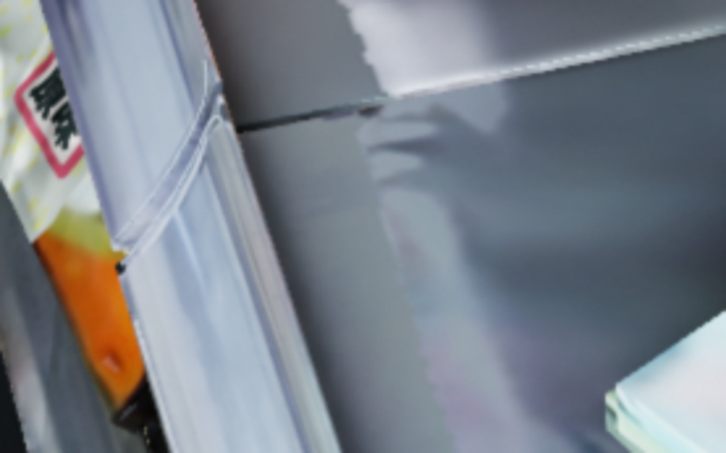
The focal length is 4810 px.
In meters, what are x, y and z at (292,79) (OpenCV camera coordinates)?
(-0.017, -0.035, 1.142)

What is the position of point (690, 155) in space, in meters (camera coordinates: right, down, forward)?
(0.076, -0.016, 1.112)

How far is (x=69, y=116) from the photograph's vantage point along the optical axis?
1.625 metres

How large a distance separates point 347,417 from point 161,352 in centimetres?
7.9

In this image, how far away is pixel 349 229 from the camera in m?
1.102

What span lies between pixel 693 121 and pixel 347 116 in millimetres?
81

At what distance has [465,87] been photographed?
1136 millimetres

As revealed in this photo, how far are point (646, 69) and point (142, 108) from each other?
122mm

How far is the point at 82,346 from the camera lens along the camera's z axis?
1.596m

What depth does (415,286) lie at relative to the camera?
1.086 m

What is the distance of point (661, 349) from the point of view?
106.5cm

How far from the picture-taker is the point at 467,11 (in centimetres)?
115.7

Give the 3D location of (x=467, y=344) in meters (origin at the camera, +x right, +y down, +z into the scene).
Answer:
(0.023, 0.026, 1.071)

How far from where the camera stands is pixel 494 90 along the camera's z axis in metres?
1.134

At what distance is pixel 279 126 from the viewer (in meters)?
1.130
